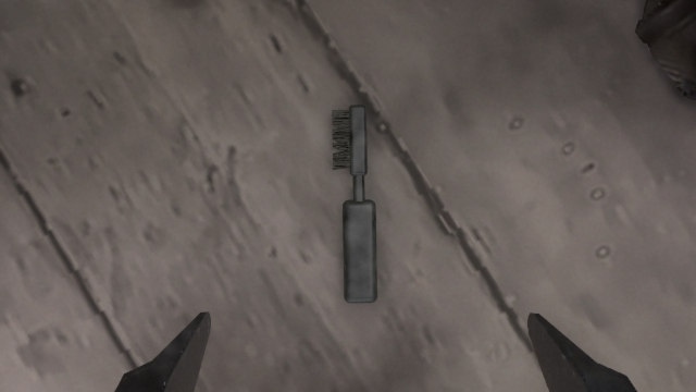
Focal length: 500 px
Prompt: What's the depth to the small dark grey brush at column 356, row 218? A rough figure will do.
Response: Approx. 10 inches

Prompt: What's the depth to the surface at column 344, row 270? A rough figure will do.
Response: Approx. 10 inches

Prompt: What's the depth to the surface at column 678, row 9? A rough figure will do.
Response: Approx. 10 inches

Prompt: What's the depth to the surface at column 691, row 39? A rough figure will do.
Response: Approx. 10 inches

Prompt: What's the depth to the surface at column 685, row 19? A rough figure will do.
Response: Approx. 10 inches

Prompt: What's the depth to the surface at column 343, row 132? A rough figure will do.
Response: Approx. 10 inches

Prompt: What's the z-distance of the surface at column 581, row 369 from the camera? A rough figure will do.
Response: Approx. 5 inches

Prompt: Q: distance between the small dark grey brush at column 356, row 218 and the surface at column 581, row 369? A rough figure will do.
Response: Approx. 5 inches

